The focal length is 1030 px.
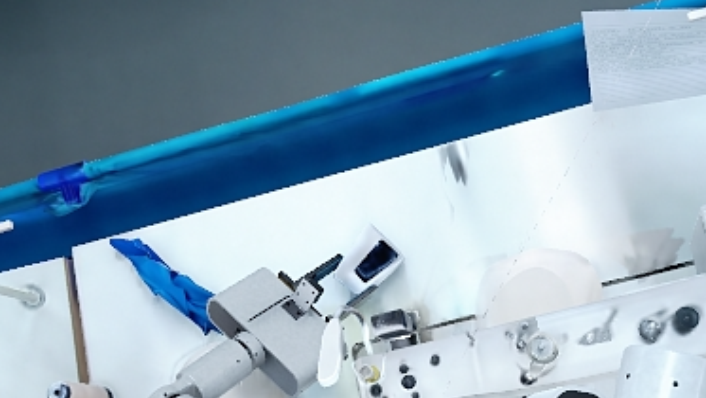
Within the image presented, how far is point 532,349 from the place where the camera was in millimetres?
1077

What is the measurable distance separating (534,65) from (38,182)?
0.750m

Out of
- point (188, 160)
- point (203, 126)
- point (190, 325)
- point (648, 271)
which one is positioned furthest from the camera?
point (203, 126)

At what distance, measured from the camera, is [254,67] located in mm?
2383

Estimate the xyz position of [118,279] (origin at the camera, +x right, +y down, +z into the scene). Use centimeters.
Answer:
(-33.7, 11.6, 147.3)

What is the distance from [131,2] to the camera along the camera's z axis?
2.510 m

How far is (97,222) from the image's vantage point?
1.693 m

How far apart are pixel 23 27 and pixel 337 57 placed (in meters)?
0.819

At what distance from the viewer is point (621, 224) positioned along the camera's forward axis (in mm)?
1319

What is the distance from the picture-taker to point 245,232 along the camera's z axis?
1445mm

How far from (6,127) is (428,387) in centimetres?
171.3

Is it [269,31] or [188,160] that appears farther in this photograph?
[269,31]

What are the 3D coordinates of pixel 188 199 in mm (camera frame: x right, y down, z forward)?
(-267, 2, 1671)

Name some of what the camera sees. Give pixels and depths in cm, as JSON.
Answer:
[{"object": "white sewing machine", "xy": [672, 307], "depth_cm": 106.7}]

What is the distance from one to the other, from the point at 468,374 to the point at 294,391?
230 mm

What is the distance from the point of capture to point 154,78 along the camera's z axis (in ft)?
8.001

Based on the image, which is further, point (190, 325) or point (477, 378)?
point (190, 325)

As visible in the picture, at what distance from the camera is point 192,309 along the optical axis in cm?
140.5
